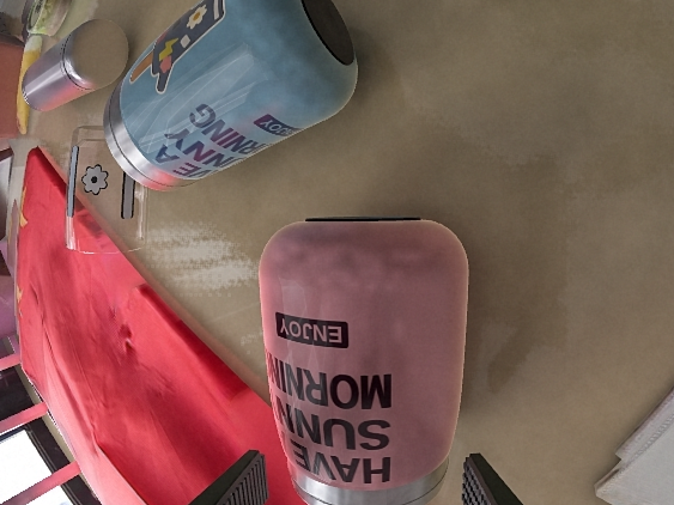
Measured left/right from the fingertips, the silver metallic cylinder at (93, 61) sits 227mm to the left.
The fingertips would draw even with the silver metallic cylinder at (93, 61) after a forward move of 38mm.
In the end effector's own frame, reaching the surface at (400, 134) takes a move of 17mm to the right, 158mm up and 14mm forward.
In the wrist camera image, the vertical offset of the silver metallic cylinder at (93, 61) from the gripper's pointing line is 267mm up.
In the left-right direction, the surface at (289, 205) is displaced from the claw by 45mm to the left.
